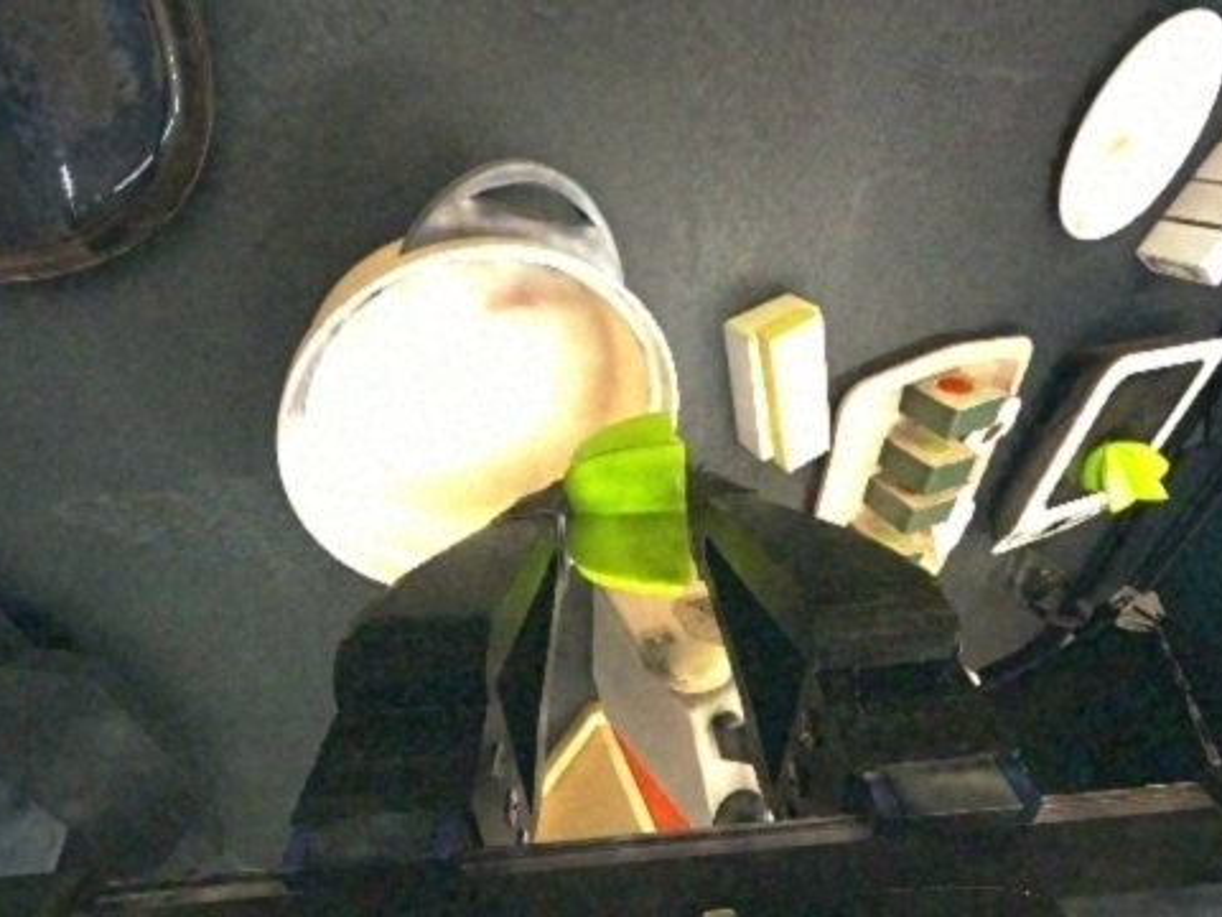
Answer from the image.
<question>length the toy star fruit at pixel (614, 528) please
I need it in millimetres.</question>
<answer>44 millimeters</answer>
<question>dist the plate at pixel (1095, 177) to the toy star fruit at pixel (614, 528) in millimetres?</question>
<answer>343 millimeters</answer>
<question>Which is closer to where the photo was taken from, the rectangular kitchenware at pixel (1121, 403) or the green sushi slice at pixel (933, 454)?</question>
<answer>The green sushi slice</answer>
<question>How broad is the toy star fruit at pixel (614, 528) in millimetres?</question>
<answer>27 millimeters</answer>
